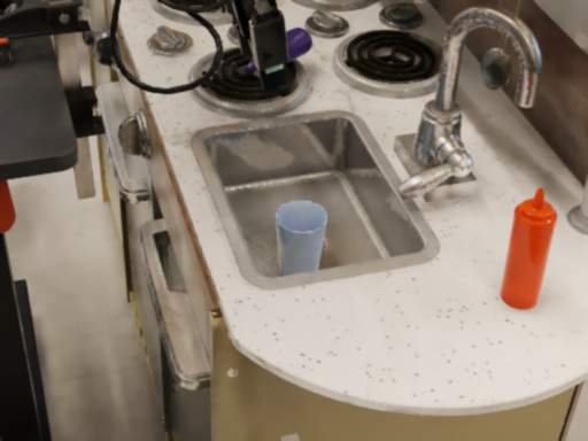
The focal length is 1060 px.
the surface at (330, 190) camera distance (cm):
113.6
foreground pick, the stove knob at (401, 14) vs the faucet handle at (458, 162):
faucet handle
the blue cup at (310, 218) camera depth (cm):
102.1
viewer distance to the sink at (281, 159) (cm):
112.7
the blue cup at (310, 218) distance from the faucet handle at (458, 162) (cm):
15.1
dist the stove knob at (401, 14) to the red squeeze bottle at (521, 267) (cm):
49.6
